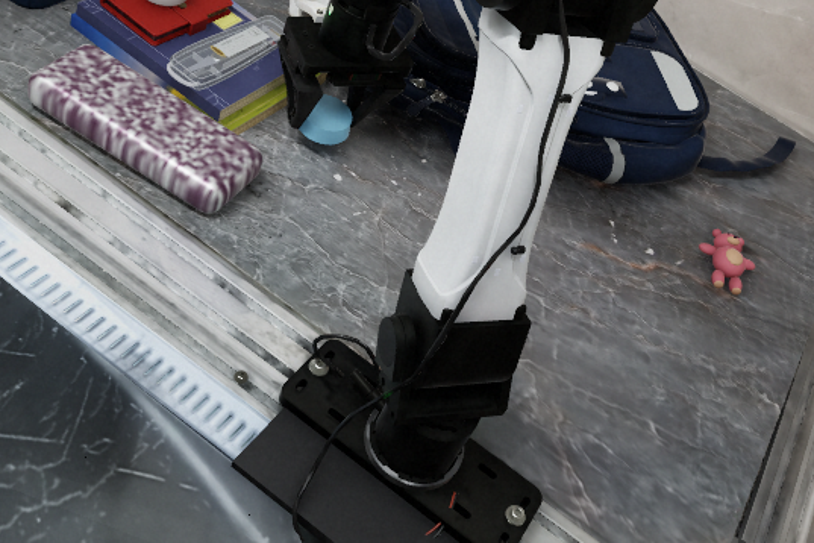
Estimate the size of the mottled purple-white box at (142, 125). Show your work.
Actual size ≈ 19.8 cm
Edge pixels: (46, 65), (242, 187)
Apparent size = √((242 - 46)² + (187 - 65)²) = 231 px
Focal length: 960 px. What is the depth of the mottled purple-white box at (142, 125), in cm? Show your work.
Distance = focal length × actual size / apparent size = 960 × 19.8 / 231 = 82.3 cm
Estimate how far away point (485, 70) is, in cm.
54.8
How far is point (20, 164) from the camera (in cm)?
77.7
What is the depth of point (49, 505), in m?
0.594
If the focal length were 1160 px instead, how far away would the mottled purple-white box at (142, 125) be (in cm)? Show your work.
Distance = focal length × actual size / apparent size = 1160 × 19.8 / 231 = 99.4 cm
